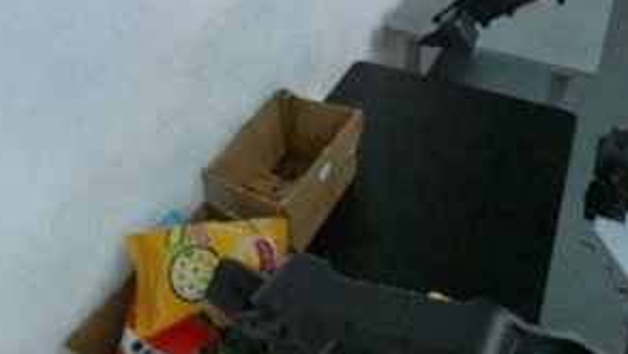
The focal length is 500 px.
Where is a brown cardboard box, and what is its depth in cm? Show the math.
Location: (296, 125)
Edges: (242, 127), (342, 194)
Size in pixels = √((342 − 242)² + (194 − 127)²) = 120 px
True size ≈ 25.0 cm
Depth = focal length × true size / size in pixels = 500 × 25.0 / 120 = 104.2 cm
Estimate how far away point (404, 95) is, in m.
1.318
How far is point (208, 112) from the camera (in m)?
0.867
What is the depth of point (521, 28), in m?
1.436
